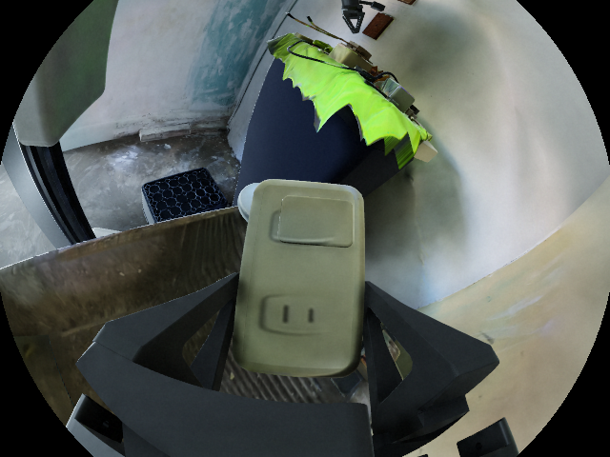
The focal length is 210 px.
Measure the straight-line distance from the neon green cloth @ (x=330, y=89) to the brown wooden block @ (x=386, y=20). Measure in millimetres.
631 millimetres.
I'd like to know which is nearer the camera: the brown wooden block @ (x=386, y=20) or the neon green cloth @ (x=330, y=89).
The neon green cloth.
Work out which of the surface at (x=324, y=252) and the surface at (x=106, y=217) is closer to the camera.
The surface at (x=324, y=252).
